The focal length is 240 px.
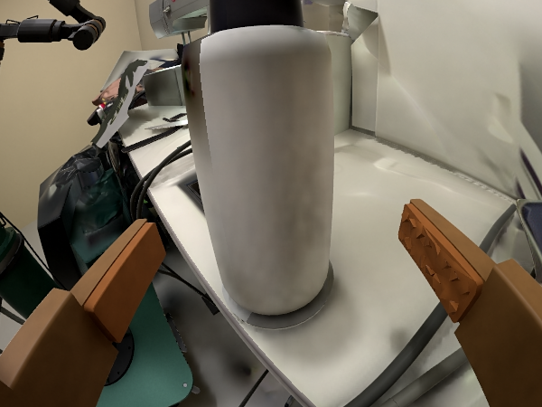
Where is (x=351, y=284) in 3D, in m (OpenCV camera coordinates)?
(0.040, 0.040, 0.109)

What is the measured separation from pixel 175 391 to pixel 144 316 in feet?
0.87

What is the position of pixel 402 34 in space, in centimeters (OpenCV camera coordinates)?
(11.7, -14.9, 15.3)

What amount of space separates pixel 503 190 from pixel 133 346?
32.80 inches

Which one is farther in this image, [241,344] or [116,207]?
[116,207]

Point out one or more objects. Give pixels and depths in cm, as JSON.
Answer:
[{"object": "black plastic bag", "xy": [61, 178], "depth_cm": 67.0}, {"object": "white cylinder", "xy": [272, 130], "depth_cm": 5.1}, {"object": "grey cord", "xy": [398, 402], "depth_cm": 4.9}]

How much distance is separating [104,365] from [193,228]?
0.398ft

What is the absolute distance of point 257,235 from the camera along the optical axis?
6.8 centimetres

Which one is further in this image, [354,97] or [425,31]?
[354,97]

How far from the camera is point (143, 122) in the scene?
0.43 meters

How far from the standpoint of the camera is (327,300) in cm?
10.4

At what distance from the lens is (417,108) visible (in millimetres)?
181

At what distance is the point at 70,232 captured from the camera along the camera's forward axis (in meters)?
0.70

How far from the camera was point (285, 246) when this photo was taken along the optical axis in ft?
0.23

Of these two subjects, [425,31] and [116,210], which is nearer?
[425,31]

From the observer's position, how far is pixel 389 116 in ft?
0.69

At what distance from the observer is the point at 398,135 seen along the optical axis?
21.3cm

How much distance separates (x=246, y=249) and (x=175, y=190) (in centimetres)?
14.7
